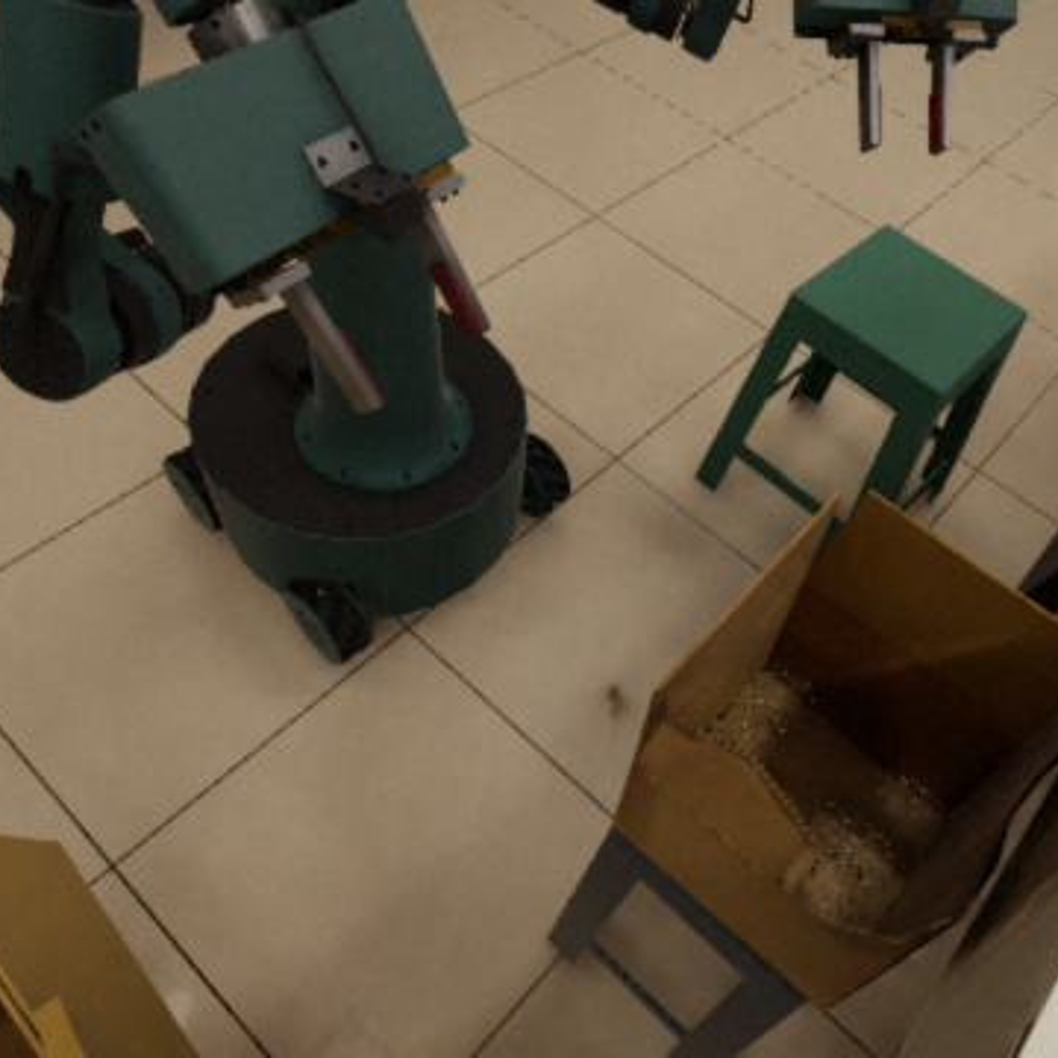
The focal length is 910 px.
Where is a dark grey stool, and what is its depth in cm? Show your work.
Position in the image: (747, 1012)
Endpoints: (578, 885), (755, 1042)
Apparent size = √((755 − 578)² + (1042 − 885)²) = 237 px
Actual size ≈ 23.2 cm
Depth = focal length × actual size / apparent size = 910 × 23.2 / 237 = 89.1 cm
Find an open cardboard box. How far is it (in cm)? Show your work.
Position in the image: (980, 653)
Endpoints: (726, 923), (975, 561)
Apparent size = √((975 − 726)² + (923 − 561)²) = 439 px
Actual size ≈ 35.3 cm
Depth = focal length × actual size / apparent size = 910 × 35.3 / 439 = 73.2 cm
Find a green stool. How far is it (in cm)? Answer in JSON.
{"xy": [889, 283], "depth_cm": 138.6}
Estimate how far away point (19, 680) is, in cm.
131.8
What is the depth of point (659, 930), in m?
1.240
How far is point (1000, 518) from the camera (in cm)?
174.8
